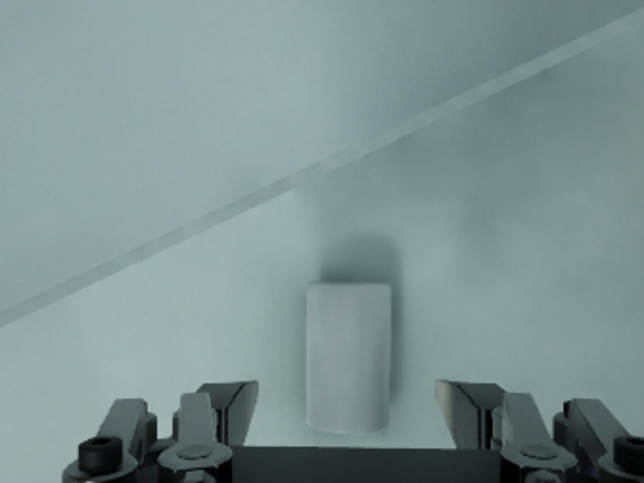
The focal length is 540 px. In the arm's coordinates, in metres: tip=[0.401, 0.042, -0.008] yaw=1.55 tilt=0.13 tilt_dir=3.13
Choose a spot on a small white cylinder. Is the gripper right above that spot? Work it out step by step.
Small white cylinder: pixel (345, 378)
Spot straight below the gripper: (344, 378)
Offset right in the image: about 0.001 m
Offset up in the image: about 0.000 m
Image right, in the arm's axes = (cos(yaw), sin(yaw)) = (cos(1.55), sin(1.55)) = (0.021, 1.000)
Image up, in the arm's axes = (-sin(yaw), cos(yaw)) = (-1.000, 0.021)
Move = offset right * image right + offset up * image up = 0.001 * (0.021, 1.000) + 0.000 * (-1.000, 0.021) = (0.000, 0.001) m
Goal = tip + move = (0.401, 0.042) + (0.000, 0.001) = (0.401, 0.043) m
Length of the move = sqrt(0.000^2 + 0.001^2) = 0.001 m
Lined up (within 0.02 m)? 0.001 < 0.02, so yes
